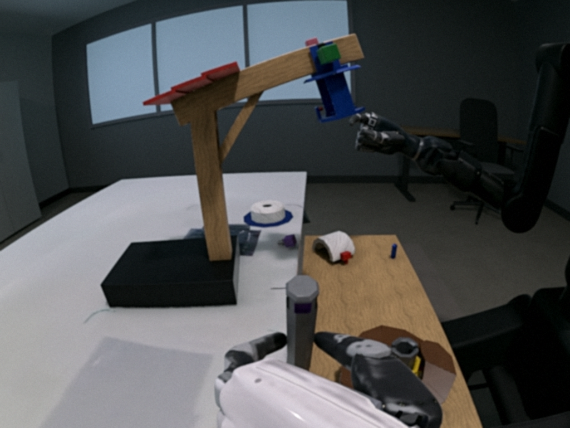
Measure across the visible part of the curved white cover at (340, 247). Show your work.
Physical span ≈ 8.1 cm
Edges: (319, 237), (352, 254)
Apparent span = √((352 - 319)² + (254 - 237)²) = 37 px
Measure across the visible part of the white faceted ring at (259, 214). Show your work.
Physical span ≈ 10.5 cm
Edges: (243, 216), (289, 211)
Apparent span = √((289 - 243)² + (216 - 211)²) = 46 px
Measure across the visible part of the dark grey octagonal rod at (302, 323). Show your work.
Physical span ≈ 1.8 cm
Edges: (286, 323), (316, 323)
Apparent span = 316 - 286 = 30 px
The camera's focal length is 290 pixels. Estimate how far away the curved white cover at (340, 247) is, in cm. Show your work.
Distance = focal length × physical span / apparent span = 290 × 8.1 / 37 = 63.5 cm
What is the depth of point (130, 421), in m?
0.197
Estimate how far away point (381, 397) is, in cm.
10.3
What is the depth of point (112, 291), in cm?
34.0
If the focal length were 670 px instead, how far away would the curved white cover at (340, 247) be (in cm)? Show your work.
Distance = focal length × physical span / apparent span = 670 × 8.1 / 37 = 146.7 cm
